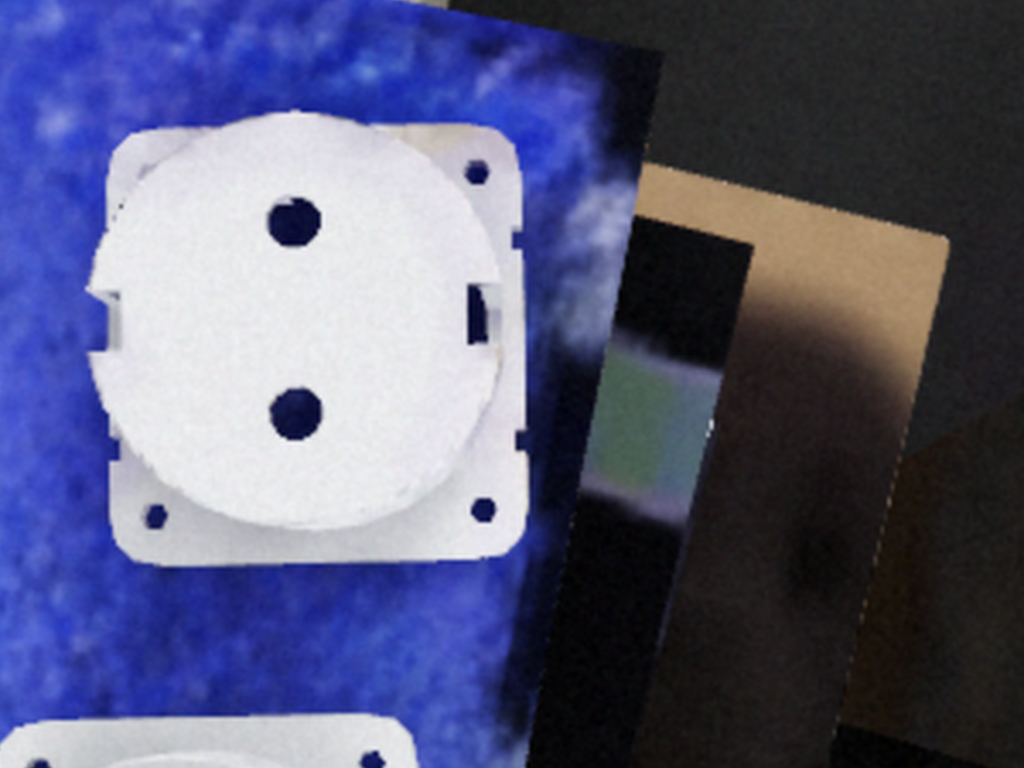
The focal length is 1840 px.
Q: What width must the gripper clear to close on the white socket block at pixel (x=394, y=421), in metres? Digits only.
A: 0.044
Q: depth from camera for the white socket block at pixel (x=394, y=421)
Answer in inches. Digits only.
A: 7.2
